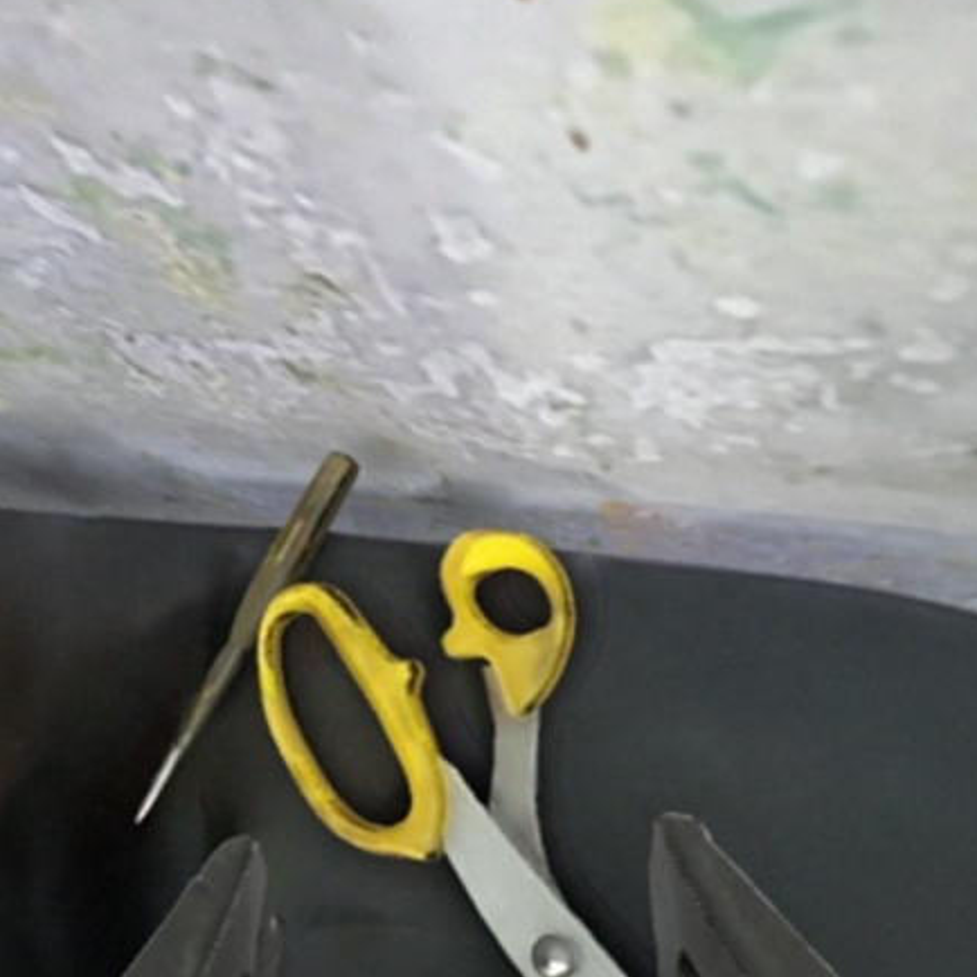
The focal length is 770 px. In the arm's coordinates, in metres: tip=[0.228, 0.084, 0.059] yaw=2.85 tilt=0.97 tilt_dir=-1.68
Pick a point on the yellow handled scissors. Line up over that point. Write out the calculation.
Yellow handled scissors: at (509, 890)
Spot straight below the gripper: (579, 857)
Offset right in the picture ≈ -0.018 m
Offset up in the picture ≈ -0.007 m
Picture right, in the arm's axes = (cos(yaw), sin(yaw)) = (cos(2.85), sin(2.85)) = (-0.958, 0.287)
Picture up, in the arm's axes = (-sin(yaw), cos(yaw)) = (-0.287, -0.958)
Move = offset right × picture right + offset up × picture up = -0.018 × (-0.958, 0.287) + (-0.007) × (-0.287, -0.958) = (0.019, 0.002) m
Goal = tip + move = (0.228, 0.084) + (0.019, 0.002) = (0.247, 0.086) m
Length of the move = √(0.019² + 0.002²) = 0.019 m
Lined up before moving (within 0.02 m)? 0.019 < 0.02, so yes
